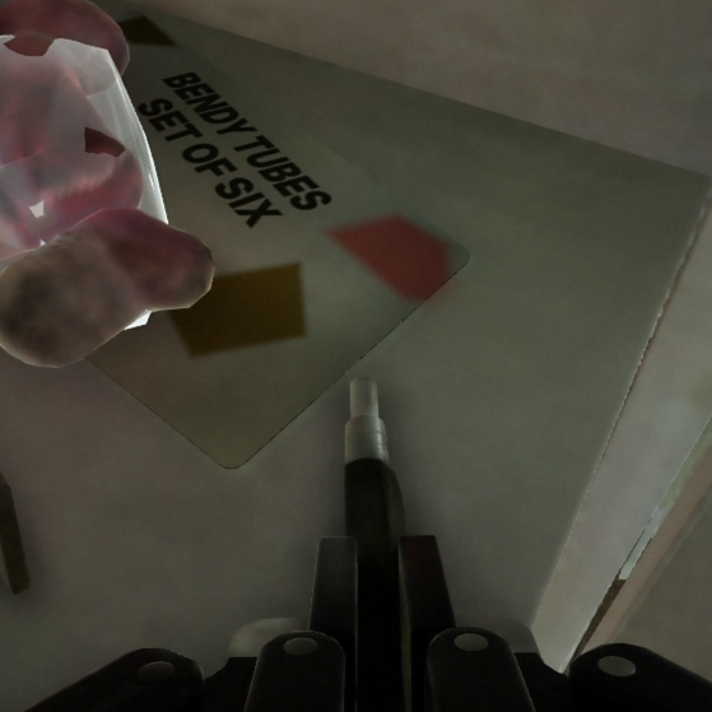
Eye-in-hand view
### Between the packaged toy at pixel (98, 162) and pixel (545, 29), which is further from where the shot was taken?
pixel (545, 29)

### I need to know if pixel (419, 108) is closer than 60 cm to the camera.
Yep.

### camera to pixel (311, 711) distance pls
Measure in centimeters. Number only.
9.9

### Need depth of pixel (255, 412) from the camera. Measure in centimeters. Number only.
20.1

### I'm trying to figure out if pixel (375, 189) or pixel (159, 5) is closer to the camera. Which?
pixel (375, 189)

